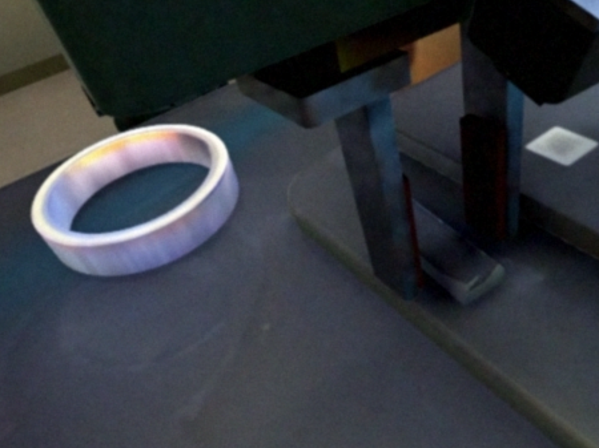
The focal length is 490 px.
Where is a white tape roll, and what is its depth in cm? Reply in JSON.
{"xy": [91, 166], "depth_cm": 25.6}
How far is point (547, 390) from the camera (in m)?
0.13
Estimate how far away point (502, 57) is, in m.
0.09
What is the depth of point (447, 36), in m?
0.27
